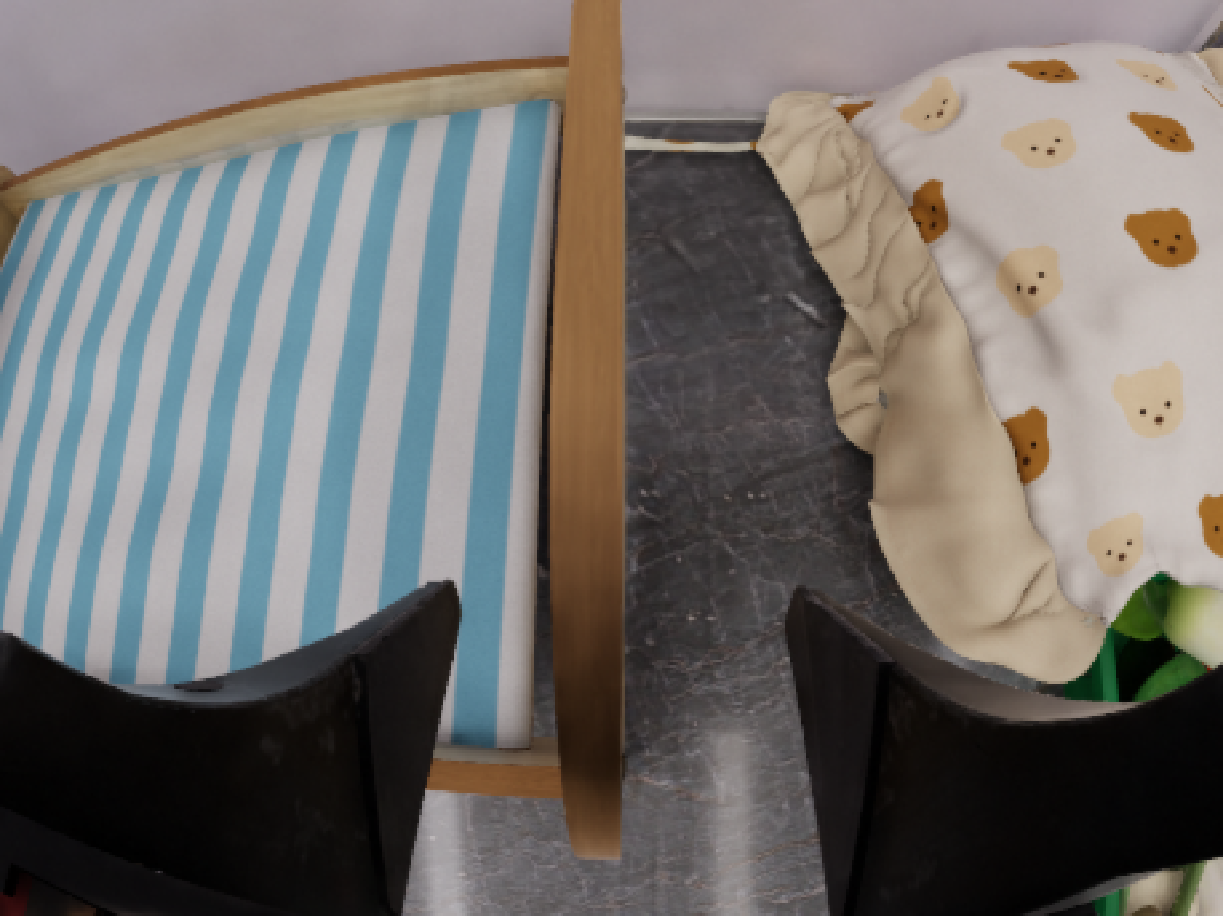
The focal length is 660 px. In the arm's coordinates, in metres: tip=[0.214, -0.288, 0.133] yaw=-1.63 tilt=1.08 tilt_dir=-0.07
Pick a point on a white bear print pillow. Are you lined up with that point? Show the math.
White bear print pillow: at (1040, 335)
Going straight down, the gripper lands at: (624, 631)
Offset right in the picture: about 0.200 m
Offset up in the picture: about 0.127 m
Picture right, in the arm's axes = (cos(yaw), sin(yaw)) = (cos(-1.63), sin(-1.63)) = (-0.059, -0.998)
Picture up, in the arm's axes = (-sin(yaw), cos(yaw)) = (0.998, -0.059)
Move = offset right * picture right + offset up * picture up = 0.200 * (-0.059, -0.998) + 0.127 * (0.998, -0.059) = (0.115, -0.207) m
Goal = tip + move = (0.214, -0.288) + (0.115, -0.207) = (0.329, -0.495) m
Length of the move = sqrt(0.115^2 + (-0.207)^2) = 0.237 m
Lined up (within 0.02 m)? 0.237 >= 0.02, so no
